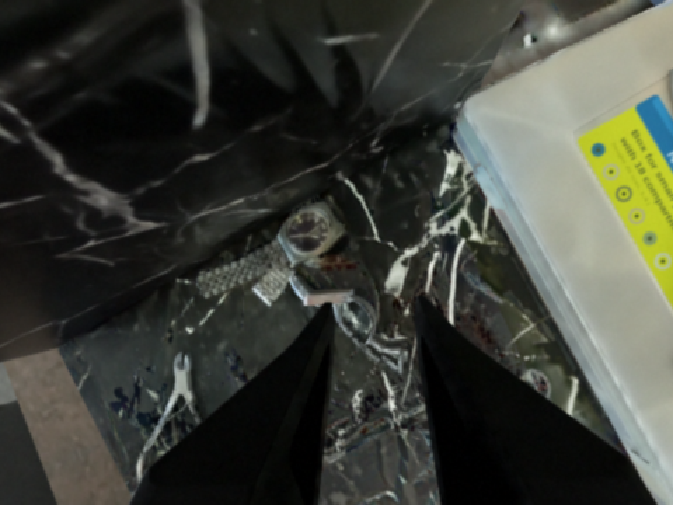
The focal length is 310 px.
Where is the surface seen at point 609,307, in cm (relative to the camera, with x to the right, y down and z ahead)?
(13.4, 2.7, 13.5)

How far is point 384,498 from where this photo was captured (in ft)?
0.671

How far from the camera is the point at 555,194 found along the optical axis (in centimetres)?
14.0

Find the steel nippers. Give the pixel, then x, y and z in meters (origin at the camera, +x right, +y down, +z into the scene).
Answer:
(181,375), at (-0.106, 0.086, 0.228)

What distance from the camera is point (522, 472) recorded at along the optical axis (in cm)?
4.2

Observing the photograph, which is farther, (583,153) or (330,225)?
(330,225)

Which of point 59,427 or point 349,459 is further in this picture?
point 59,427

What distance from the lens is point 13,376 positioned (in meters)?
0.265

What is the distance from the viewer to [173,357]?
23.8 cm

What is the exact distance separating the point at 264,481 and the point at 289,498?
0.020m

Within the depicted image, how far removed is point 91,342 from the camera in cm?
25.1

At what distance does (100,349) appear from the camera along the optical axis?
25.0 cm

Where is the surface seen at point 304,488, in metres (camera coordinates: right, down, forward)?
(-0.008, 0.068, 0.090)

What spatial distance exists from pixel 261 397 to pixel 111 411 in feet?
0.811

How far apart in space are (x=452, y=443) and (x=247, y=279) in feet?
0.566

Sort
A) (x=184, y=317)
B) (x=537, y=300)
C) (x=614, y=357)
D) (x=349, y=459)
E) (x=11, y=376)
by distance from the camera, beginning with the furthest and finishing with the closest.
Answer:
1. (x=11, y=376)
2. (x=184, y=317)
3. (x=349, y=459)
4. (x=537, y=300)
5. (x=614, y=357)

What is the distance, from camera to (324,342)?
10.1 centimetres

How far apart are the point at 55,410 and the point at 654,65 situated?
0.446 meters

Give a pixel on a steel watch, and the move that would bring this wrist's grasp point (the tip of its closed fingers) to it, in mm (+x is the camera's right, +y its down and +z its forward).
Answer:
(313, 219), offset (-30, -45, 89)
